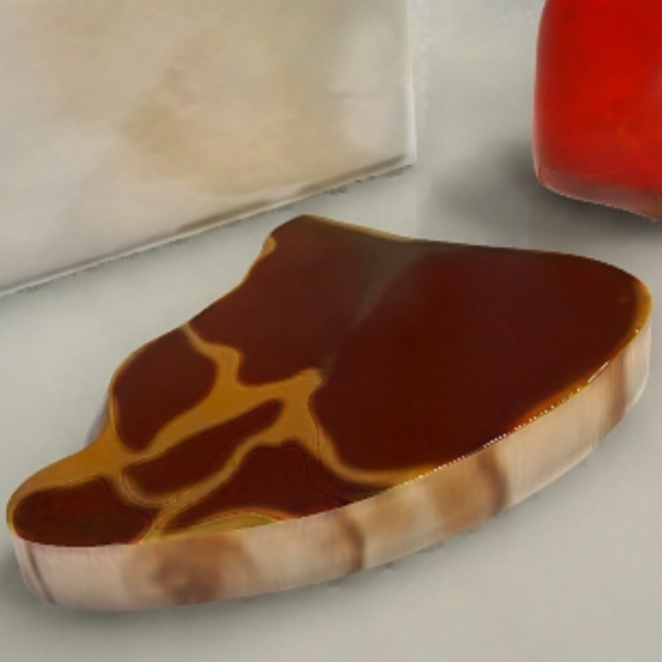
* **point (610, 179) depth:** 15.1 cm.
* **d_depth(the wooden box @ (185, 85), the brown toy steak @ (198, 482)):** 6.0 cm.
* **camera range to point (302, 90):** 16.5 cm.
